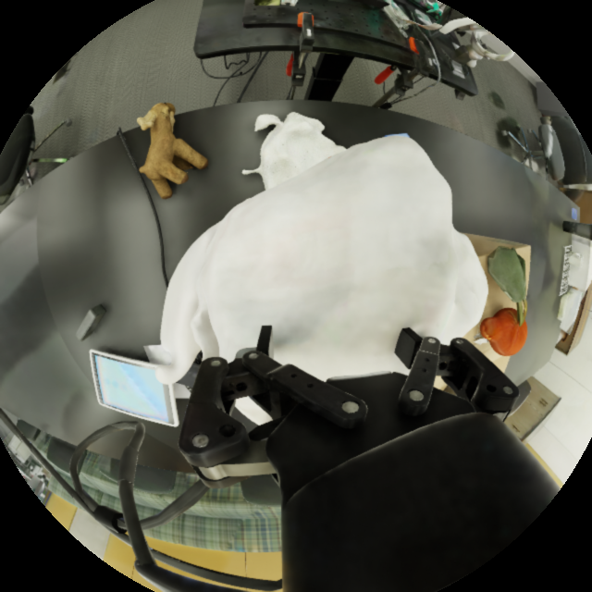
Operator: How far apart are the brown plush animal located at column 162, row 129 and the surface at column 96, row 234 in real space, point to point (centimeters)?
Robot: 30.6 cm
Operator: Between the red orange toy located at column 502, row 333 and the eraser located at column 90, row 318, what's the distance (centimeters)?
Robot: 84.6 cm
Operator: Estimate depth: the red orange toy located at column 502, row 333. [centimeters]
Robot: 23.6 cm
